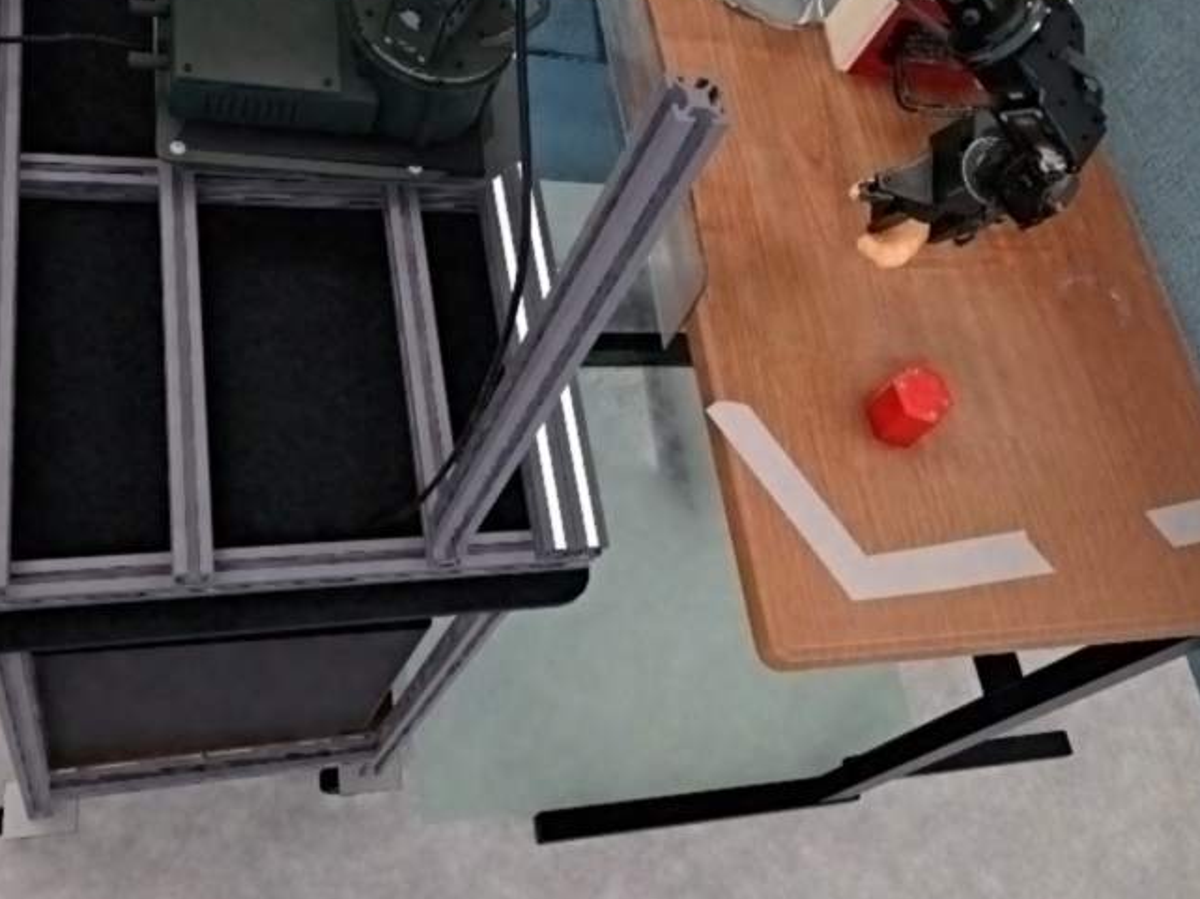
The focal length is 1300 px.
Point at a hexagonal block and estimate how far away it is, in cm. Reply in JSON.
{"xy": [903, 427], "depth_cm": 83.0}
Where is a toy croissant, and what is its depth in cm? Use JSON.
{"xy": [883, 253], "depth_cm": 81.5}
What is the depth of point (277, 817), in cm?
125.7
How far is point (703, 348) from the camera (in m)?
0.843
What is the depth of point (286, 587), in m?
0.712
